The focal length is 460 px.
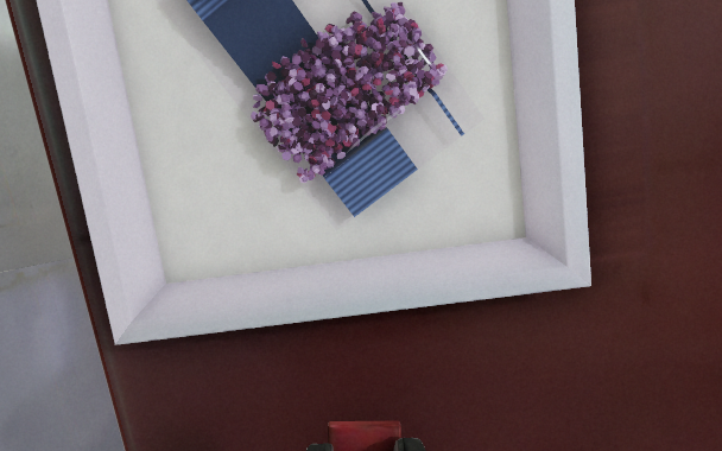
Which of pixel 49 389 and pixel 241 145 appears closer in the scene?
pixel 241 145

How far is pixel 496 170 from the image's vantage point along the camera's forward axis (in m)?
0.133

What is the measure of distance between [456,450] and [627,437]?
0.056 meters

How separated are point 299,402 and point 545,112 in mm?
116

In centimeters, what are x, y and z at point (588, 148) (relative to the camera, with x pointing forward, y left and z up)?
(13.6, -6.7, 2.3)

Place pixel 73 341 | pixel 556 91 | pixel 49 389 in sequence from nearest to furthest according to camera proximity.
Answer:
pixel 556 91
pixel 49 389
pixel 73 341

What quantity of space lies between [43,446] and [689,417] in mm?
520

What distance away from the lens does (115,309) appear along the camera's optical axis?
0.429 ft

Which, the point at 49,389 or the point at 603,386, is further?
the point at 49,389

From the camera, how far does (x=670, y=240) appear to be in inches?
5.53

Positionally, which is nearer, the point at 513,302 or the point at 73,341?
the point at 513,302

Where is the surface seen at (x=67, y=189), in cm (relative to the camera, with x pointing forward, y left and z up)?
(14.0, 9.0, 1.1)

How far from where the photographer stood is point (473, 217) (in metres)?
0.135

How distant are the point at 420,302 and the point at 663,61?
0.322ft

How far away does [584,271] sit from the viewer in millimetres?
128

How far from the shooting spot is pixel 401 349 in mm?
147

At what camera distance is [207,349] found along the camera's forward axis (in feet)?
0.484

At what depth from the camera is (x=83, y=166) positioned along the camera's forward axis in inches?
4.90

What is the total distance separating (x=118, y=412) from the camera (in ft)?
0.497

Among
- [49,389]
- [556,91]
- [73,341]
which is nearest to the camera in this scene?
[556,91]

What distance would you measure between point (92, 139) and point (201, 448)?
10.4 cm

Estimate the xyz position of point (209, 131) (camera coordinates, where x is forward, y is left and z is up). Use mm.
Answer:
(132, 44, 27)

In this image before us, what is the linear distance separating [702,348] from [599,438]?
1.71 inches
